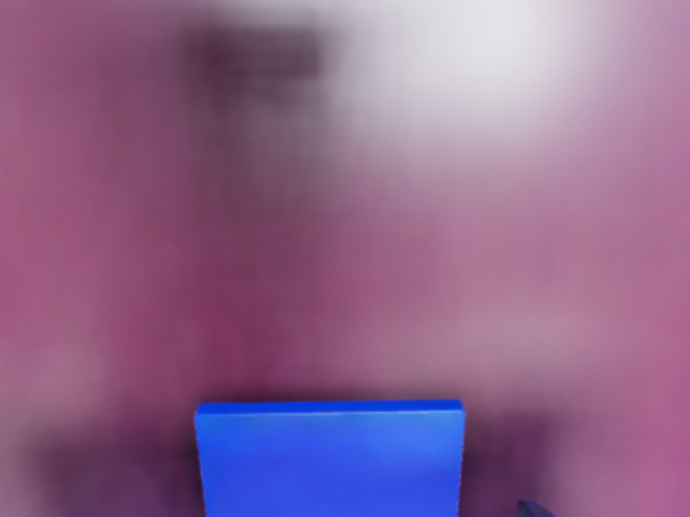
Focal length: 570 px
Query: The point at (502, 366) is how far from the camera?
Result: The depth is 10.3 cm.
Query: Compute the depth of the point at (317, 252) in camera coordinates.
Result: Approximately 9.4 cm.
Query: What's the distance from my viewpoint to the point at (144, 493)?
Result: Looks like 11.2 cm.
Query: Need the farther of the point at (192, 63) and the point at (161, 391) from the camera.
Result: My answer is the point at (161, 391).
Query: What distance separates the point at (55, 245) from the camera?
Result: About 9.2 cm.
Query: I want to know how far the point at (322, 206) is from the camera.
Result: It's 9.1 cm away.
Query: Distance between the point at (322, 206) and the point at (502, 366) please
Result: They're about 4.4 cm apart.
